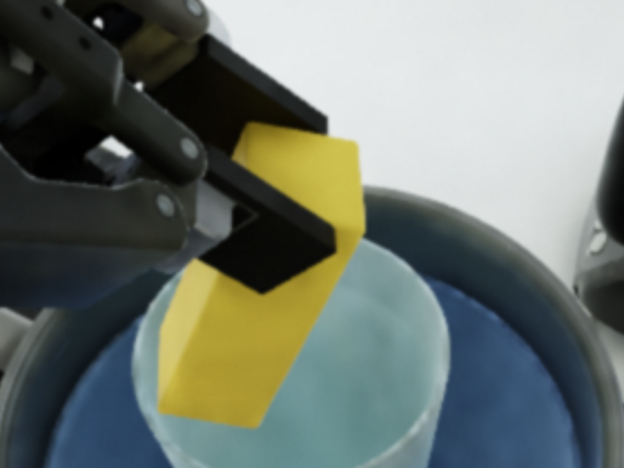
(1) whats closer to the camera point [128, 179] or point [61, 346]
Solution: point [128, 179]
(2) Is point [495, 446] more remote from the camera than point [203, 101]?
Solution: yes
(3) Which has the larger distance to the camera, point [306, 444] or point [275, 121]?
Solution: point [306, 444]
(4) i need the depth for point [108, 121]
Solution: ~26.4 centimeters
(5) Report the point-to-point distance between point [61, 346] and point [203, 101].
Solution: ~19.0 centimeters
